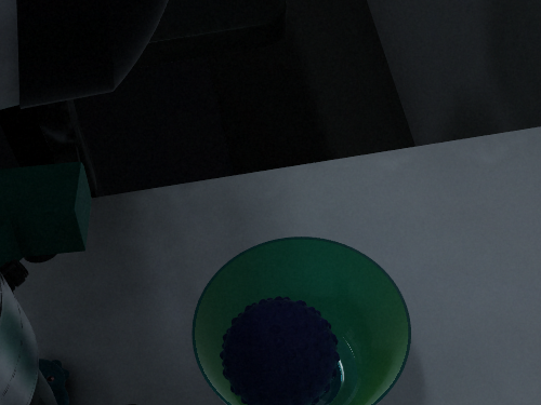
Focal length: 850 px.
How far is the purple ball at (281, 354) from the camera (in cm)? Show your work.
Real span ≈ 8.1 cm
Edge pixels: (229, 381), (331, 330)
Span in the image = √((331 - 229)² + (381 - 330)²) = 114 px
Depth = focal length × real span / span in the image = 850 × 8.1 / 114 = 60.4 cm
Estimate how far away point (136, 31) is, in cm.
27.0
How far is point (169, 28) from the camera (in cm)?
69.9
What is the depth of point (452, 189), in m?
0.75
